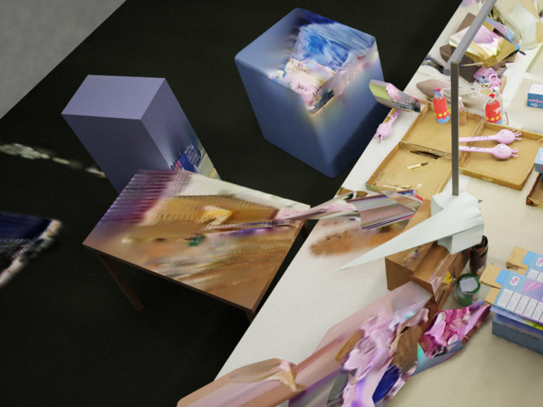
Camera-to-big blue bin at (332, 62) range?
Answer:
4.46m
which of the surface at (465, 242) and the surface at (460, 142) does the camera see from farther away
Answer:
the surface at (460, 142)
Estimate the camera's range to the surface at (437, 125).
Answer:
3.84m
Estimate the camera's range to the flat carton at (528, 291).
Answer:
2.75m
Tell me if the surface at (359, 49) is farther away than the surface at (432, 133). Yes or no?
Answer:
yes
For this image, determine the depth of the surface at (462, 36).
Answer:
3.90m
